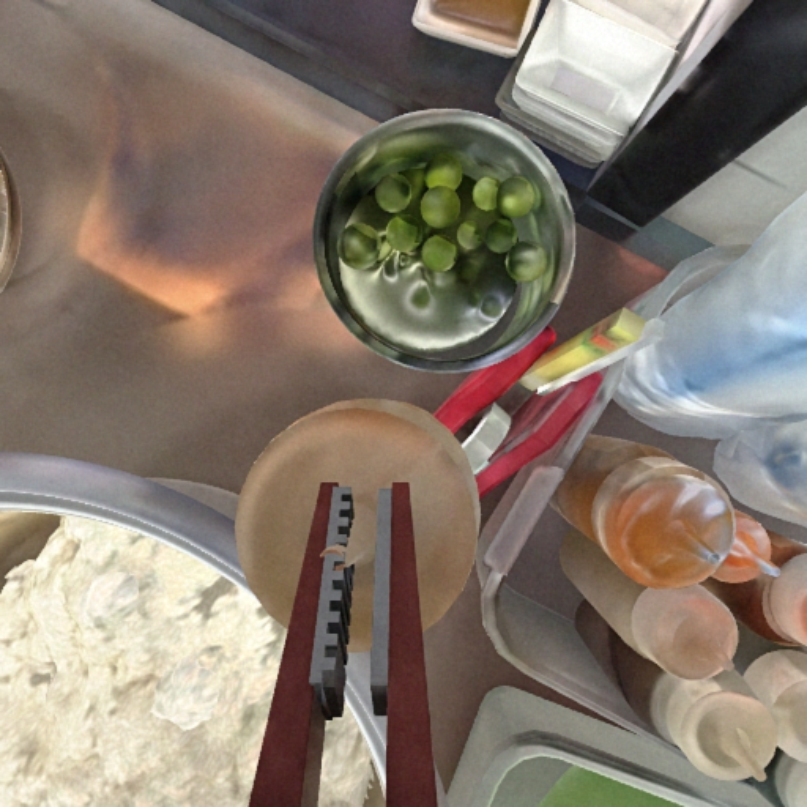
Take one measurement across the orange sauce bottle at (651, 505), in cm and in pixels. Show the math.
True size: about 6.3 cm
Edges: (616, 565), (679, 460)
Size in pixels = sqrt((679 - 616)^2 + (565 - 460)^2) = 122 px
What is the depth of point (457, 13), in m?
0.36
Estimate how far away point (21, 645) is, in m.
0.39
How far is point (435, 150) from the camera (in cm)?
34.1
